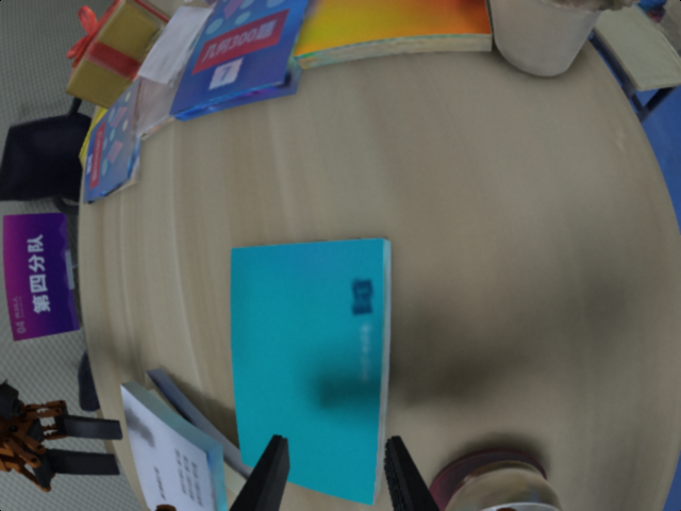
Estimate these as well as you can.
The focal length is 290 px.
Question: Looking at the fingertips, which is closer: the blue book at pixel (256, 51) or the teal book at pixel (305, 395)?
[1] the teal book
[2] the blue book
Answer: 1

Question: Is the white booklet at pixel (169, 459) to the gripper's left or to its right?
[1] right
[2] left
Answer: 2

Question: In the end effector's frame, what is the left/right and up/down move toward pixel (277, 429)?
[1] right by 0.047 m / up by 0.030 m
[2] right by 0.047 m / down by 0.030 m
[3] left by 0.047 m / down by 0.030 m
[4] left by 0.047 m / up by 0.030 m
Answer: 3

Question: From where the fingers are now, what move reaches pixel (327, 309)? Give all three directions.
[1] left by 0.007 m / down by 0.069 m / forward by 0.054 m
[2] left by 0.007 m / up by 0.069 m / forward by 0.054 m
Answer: 2

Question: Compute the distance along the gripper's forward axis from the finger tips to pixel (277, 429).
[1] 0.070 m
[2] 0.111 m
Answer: 1

